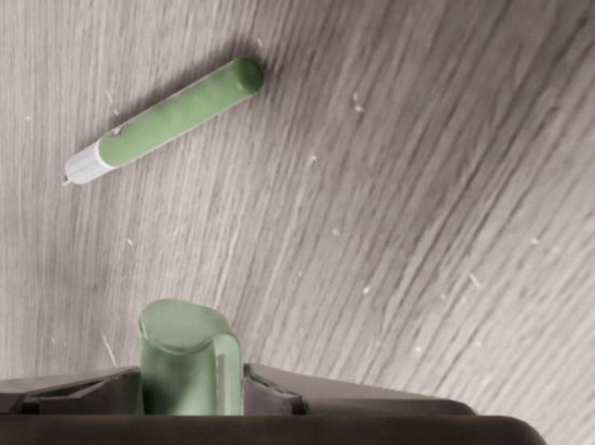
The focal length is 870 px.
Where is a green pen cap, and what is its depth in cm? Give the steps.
Position in the image: (177, 378)
Edge pixels: (139, 356), (240, 356)
Apparent size = 240 − 139 = 101 px
Actual size ≈ 1.8 cm
Depth = focal length × actual size / apparent size = 870 × 1.8 / 101 = 15.5 cm
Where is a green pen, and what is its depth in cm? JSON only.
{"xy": [189, 103], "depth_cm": 23.1}
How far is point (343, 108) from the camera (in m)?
0.204
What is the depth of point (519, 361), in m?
0.198
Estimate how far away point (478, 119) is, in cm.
17.7
